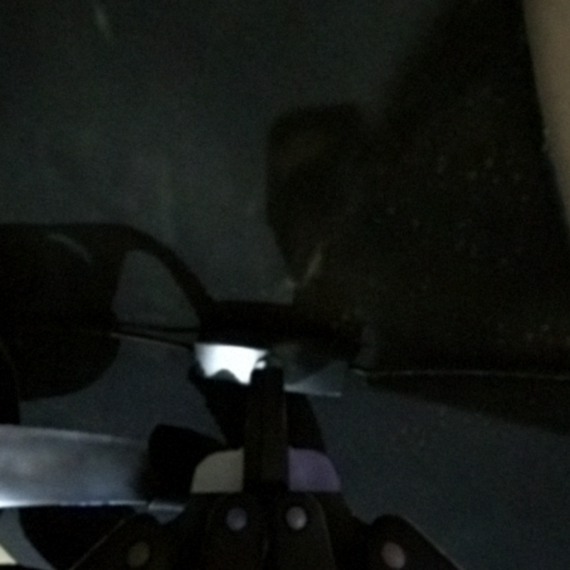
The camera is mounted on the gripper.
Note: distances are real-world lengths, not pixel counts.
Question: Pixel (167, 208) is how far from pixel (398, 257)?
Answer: 82 millimeters

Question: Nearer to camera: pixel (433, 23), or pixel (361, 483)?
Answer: pixel (433, 23)

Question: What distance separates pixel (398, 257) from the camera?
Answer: 110 millimeters

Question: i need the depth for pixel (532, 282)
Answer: 106 millimeters

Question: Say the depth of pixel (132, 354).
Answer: 143 millimeters

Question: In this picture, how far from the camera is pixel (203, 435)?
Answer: 130 millimeters

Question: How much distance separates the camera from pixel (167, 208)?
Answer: 112 millimeters

